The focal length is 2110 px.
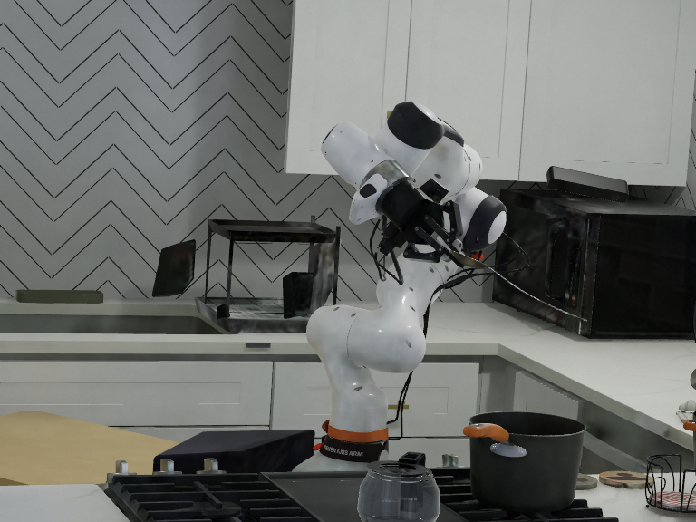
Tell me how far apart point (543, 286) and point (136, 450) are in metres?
1.356

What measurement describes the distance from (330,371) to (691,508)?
2.645 feet

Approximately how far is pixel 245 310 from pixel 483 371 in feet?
2.058

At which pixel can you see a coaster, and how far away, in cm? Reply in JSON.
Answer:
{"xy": [640, 481], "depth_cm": 372.8}

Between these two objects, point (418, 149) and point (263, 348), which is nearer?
point (418, 149)

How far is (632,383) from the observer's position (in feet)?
15.550

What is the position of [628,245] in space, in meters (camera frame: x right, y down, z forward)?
(0.703, -0.040, 5.278)

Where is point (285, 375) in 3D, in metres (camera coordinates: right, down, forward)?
(-0.151, 0.274, 5.041)

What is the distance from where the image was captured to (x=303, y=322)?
202.37 inches

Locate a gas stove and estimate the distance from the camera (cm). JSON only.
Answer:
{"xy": [133, 487], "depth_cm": 340.3}

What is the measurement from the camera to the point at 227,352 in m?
4.976

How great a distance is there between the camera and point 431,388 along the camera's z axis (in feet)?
16.948

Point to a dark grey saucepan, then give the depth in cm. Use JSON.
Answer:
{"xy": [540, 458], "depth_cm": 333.7}

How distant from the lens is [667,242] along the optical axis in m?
5.317

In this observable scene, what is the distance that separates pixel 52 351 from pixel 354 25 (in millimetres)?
1148

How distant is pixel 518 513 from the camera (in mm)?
3527

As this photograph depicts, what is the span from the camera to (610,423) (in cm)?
463.5

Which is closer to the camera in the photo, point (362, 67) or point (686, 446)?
point (686, 446)

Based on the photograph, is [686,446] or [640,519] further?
[686,446]

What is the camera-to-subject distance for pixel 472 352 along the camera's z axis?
5166 millimetres
